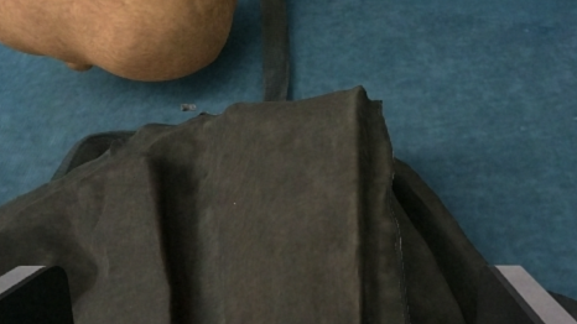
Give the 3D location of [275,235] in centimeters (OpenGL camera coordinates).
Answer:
(-0.4, -2.5, -14.3)

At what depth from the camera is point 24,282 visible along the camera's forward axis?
0.082 m

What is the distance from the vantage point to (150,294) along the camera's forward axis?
0.220m

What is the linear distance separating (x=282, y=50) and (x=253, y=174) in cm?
22.3

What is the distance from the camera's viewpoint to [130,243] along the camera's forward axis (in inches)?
9.36

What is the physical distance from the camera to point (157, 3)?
0.982ft

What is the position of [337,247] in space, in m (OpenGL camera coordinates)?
(0.015, -0.026, -0.126)

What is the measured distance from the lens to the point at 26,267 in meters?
0.088

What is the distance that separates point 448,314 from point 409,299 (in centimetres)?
1.8

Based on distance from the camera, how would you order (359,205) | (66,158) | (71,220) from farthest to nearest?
(66,158), (71,220), (359,205)

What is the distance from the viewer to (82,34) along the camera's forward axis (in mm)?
320

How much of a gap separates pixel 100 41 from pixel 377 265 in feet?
0.904

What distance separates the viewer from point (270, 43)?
381 mm

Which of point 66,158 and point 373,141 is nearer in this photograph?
point 373,141

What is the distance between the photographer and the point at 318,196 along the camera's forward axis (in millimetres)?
139

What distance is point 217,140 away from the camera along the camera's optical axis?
9.26 inches

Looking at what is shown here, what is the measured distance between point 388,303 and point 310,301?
23 mm

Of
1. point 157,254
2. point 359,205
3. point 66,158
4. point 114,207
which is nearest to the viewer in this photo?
point 359,205

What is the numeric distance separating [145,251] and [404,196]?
14.0 cm

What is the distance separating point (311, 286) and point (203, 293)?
115mm

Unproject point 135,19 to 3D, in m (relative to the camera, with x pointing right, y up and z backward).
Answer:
(-0.102, 0.098, -0.301)

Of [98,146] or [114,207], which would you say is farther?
[98,146]

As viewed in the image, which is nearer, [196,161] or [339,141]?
[339,141]
